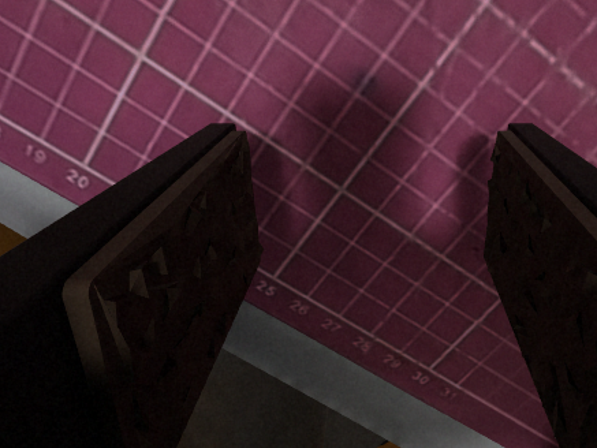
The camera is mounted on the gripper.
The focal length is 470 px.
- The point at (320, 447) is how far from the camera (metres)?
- 0.522 m
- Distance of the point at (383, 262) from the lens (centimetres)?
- 11.6 cm
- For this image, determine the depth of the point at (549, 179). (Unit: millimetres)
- 50 mm
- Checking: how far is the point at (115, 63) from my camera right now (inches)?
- 4.1 in
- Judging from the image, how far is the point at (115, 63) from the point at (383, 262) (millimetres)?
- 74 mm
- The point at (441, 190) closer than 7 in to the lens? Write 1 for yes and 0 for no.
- 1
